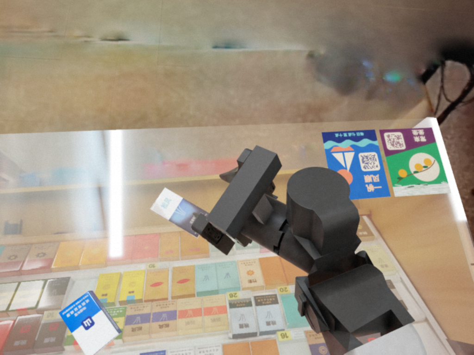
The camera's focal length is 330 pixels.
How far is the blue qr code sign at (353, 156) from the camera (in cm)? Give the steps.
Real span ≈ 14.5 cm
Edge pixels: (347, 130), (363, 198)
Apparent span = √((363 - 347)² + (198 - 130)²) = 70 px
Distance from the camera = focal length × real span / apparent span = 330 × 14.5 / 70 = 68.4 cm
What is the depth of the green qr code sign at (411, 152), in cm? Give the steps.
Real span ≈ 14.6 cm
Edge pixels: (406, 128), (422, 194)
Apparent span = √((422 - 406)² + (194 - 128)²) = 68 px
Distance from the camera = focal length × real span / apparent span = 330 × 14.6 / 68 = 70.9 cm
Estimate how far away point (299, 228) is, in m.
0.317
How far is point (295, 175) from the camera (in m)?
0.322
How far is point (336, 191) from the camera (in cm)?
30.2
